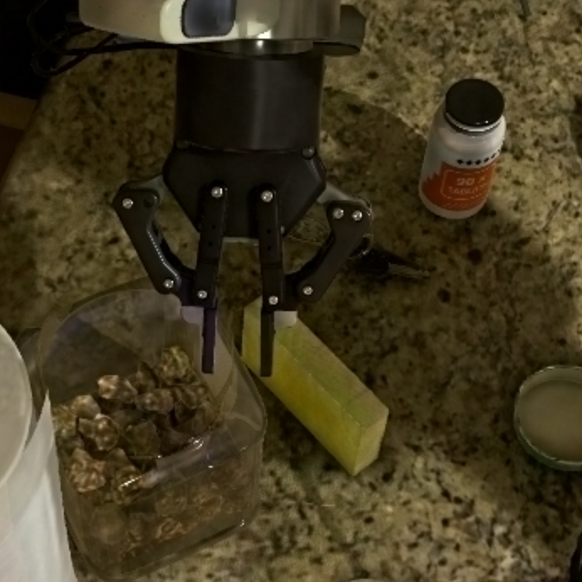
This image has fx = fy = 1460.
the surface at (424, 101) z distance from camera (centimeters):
112.1
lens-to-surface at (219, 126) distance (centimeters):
71.7
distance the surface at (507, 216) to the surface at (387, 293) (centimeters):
11.4
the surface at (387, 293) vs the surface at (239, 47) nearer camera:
surface at (239, 47)
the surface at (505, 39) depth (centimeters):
115.9
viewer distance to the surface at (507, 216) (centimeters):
106.8
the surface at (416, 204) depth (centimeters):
106.9
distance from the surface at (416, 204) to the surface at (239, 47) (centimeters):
38.2
